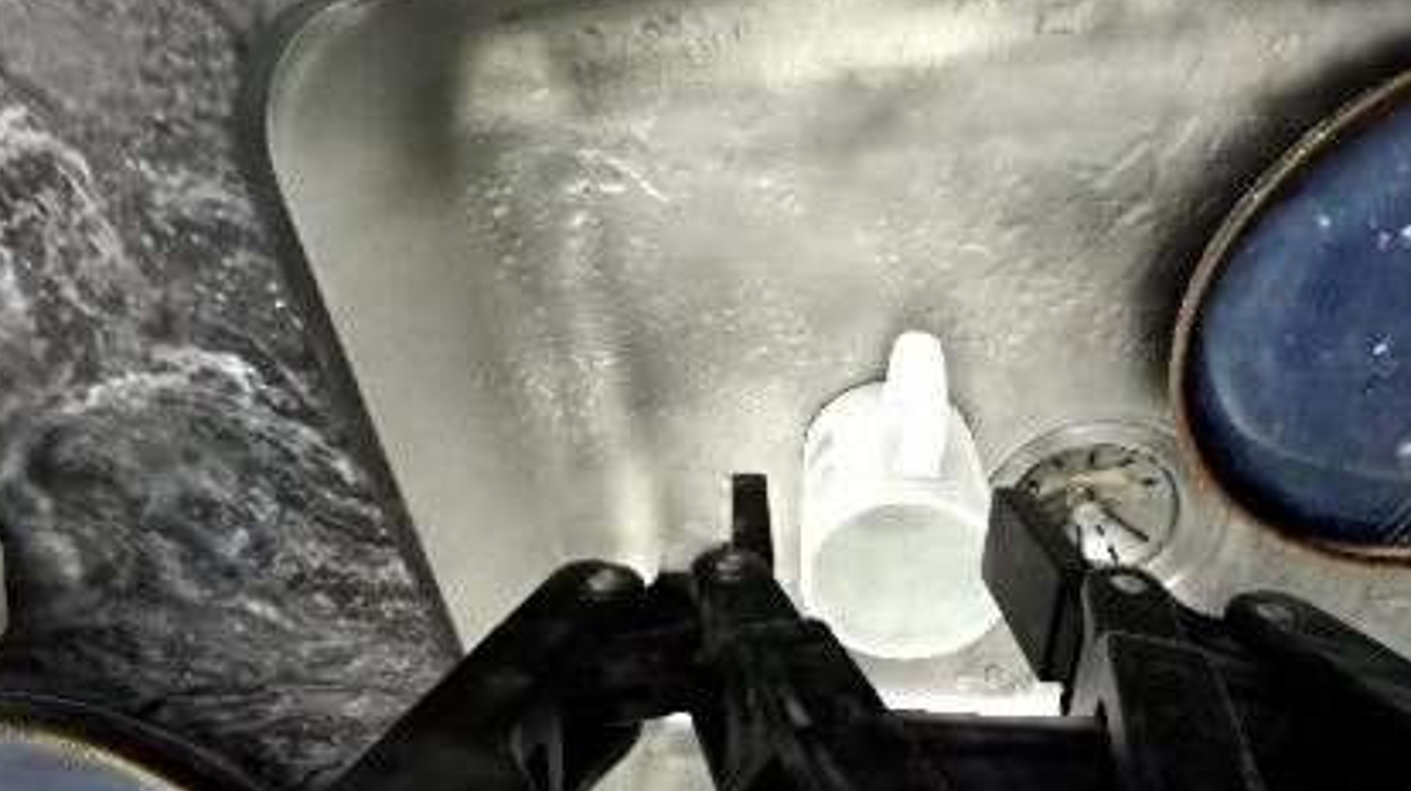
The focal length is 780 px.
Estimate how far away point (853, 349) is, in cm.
35.9
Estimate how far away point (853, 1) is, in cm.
28.2
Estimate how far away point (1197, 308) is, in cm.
30.7
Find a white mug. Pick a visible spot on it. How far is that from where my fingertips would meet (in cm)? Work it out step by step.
Where the fingertips would meet: pixel (875, 520), depth ≈ 16.7 cm
White mug: pixel (870, 489), depth ≈ 29.2 cm
Ahead = object depth - fingertip depth = 29.2 - 16.7 = 12.5 cm
Right of the fingertips ≈ 2.0 cm
Down from the fingertips ≈ 0.5 cm
Straight-line distance = sqrt(ahead^2 + right^2 + down^2) = sqrt(12.5^2 + 2.0^2 + 0.5^2) = 12.7 cm
